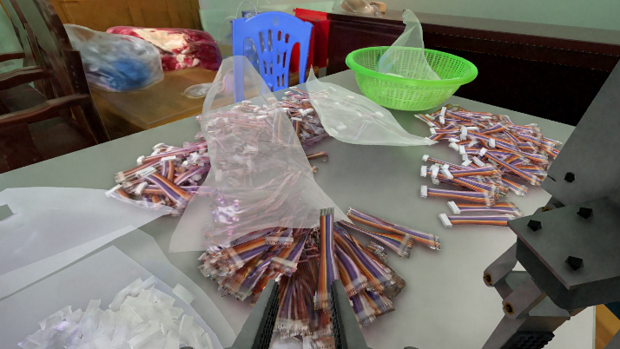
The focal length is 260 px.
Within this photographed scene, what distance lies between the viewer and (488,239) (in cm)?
32.5

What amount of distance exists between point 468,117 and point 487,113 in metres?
0.108

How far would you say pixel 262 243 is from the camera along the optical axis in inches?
10.71

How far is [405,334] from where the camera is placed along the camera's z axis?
0.765 ft

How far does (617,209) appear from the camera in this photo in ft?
0.277

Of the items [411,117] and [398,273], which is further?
[411,117]

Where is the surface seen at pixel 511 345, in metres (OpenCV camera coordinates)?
(0.111, 0.094, 0.141)

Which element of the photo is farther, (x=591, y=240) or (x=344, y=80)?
(x=344, y=80)

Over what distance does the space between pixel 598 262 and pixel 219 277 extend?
0.881ft

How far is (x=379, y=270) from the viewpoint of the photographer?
0.854 feet

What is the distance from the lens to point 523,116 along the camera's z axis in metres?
0.642

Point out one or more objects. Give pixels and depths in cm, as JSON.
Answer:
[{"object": "capped wire strip", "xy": [512, 208], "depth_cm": 36.6}, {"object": "multicoloured wire strip", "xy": [326, 254], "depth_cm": 25.0}, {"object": "clear plastic bag", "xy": [337, 116], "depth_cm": 45.1}, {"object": "green plastic basket", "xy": [394, 97], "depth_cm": 60.5}, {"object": "clear bags", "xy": [404, 60], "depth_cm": 61.3}]

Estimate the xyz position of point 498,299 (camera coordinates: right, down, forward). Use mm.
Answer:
(193, 127, 262)

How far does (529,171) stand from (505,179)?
46 millimetres

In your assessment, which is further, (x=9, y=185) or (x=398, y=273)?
(x=9, y=185)

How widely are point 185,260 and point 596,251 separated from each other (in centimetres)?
31.8

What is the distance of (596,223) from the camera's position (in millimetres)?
83

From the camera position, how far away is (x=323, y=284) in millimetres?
239
